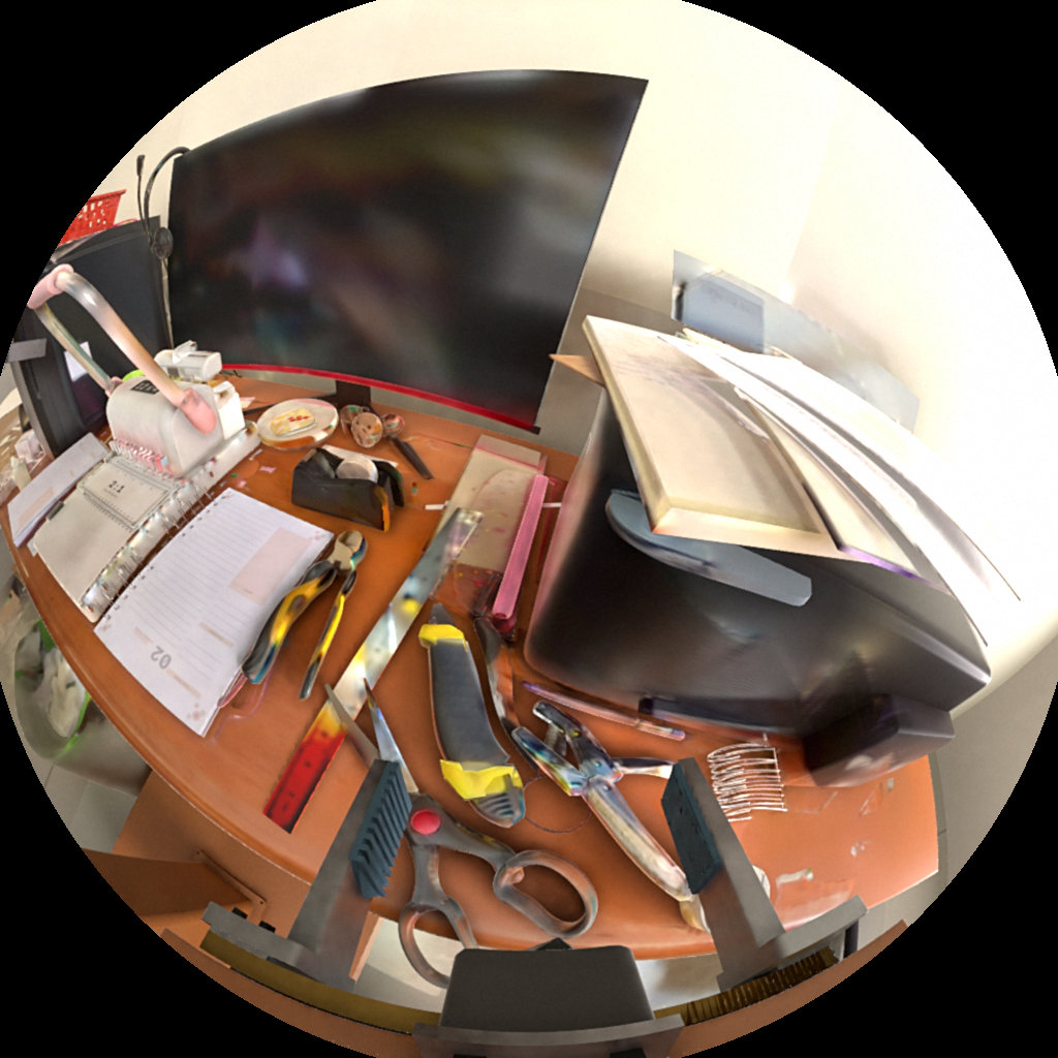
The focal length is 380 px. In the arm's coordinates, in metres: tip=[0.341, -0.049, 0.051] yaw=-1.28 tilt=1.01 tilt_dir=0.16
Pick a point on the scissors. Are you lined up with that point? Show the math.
Scissors: pixel (423, 828)
Spot straight below the gripper: (495, 811)
Offset right in the picture ~ -0.041 m
Offset up in the picture ~ -0.016 m
Picture right, in the arm's axes = (cos(yaw), sin(yaw)) = (cos(-1.28), sin(-1.28)) = (0.287, -0.958)
Picture up, in the arm's axes = (-sin(yaw), cos(yaw)) = (0.958, 0.287)
Move = offset right * picture right + offset up * picture up = -0.041 * (0.287, -0.958) + (-0.016) * (0.958, 0.287) = (-0.027, 0.035) m
Goal = tip + move = (0.341, -0.049) + (-0.027, 0.035) = (0.314, -0.014) m
Distance to move = sqrt((-0.027)**2 + 0.035**2) = 0.044 m
Lined up (within 0.02 m)? 0.044 >= 0.02, so no
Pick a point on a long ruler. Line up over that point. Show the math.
Long ruler: pixel (385, 639)
Spot straight below the gripper: (495, 811)
Offset right in the picture ~ -0.087 m
Offset up in the picture ~ 0.119 m
Picture right, in the arm's axes = (cos(yaw), sin(yaw)) = (cos(-1.28), sin(-1.28)) = (0.287, -0.958)
Picture up, in the arm's axes = (-sin(yaw), cos(yaw)) = (0.958, 0.287)
Move = offset right * picture right + offset up * picture up = -0.087 * (0.287, -0.958) + 0.119 * (0.958, 0.287) = (0.089, 0.117) m
Goal = tip + move = (0.341, -0.049) + (0.089, 0.117) = (0.430, 0.068) m
Distance to move = sqrt(0.089**2 + 0.117**2) = 0.147 m
Lined up before the move (within 0.02 m)? 0.147 >= 0.02, so no
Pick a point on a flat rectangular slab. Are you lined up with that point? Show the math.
Flat rectangular slab: pixel (522, 483)
Spot straight below the gripper: (495, 811)
Offset right in the picture ~ 0.016 m
Offset up in the picture ~ 0.333 m
Picture right, in the arm's axes = (cos(yaw), sin(yaw)) = (cos(-1.28), sin(-1.28)) = (0.287, -0.958)
Picture up, in the arm's axes = (-sin(yaw), cos(yaw)) = (0.958, 0.287)
Move = offset right * picture right + offset up * picture up = 0.016 * (0.287, -0.958) + 0.333 * (0.958, 0.287) = (0.324, 0.080) m
Goal = tip + move = (0.341, -0.049) + (0.324, 0.080) = (0.665, 0.031) m
Distance to move = sqrt(0.324**2 + 0.080**2) = 0.334 m
Lined up (within 0.02 m)? 0.334 >= 0.02, so no
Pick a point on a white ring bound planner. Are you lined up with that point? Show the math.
White ring bound planner: pixel (166, 630)
Spot straight below the gripper: (495, 811)
Offset right in the picture ~ -0.276 m
Offset up in the picture ~ 0.072 m
Picture right, in the arm's axes = (cos(yaw), sin(yaw)) = (cos(-1.28), sin(-1.28)) = (0.287, -0.958)
Picture up, in the arm's axes = (-sin(yaw), cos(yaw)) = (0.958, 0.287)
Move = offset right * picture right + offset up * picture up = -0.276 * (0.287, -0.958) + 0.072 * (0.958, 0.287) = (-0.010, 0.285) m
Goal = tip + move = (0.341, -0.049) + (-0.010, 0.285) = (0.331, 0.236) m
Distance to move = sqrt((-0.010)**2 + 0.285**2) = 0.285 m
Lined up (within 0.02 m)? 0.285 >= 0.02, so no
